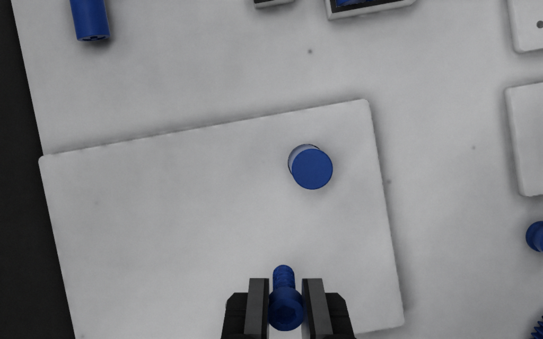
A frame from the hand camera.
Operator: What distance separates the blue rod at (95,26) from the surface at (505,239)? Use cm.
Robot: About 21.3 cm, straight-line.
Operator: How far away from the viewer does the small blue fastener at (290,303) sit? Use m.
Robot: Depth: 0.202 m.
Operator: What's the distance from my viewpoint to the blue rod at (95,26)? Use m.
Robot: It's roughly 0.266 m from the lens.
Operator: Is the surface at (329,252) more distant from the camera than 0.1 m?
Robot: Yes.
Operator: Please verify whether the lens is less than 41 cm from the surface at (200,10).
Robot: Yes.
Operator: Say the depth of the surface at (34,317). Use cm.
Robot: Roughly 29.9 cm from the viewpoint.
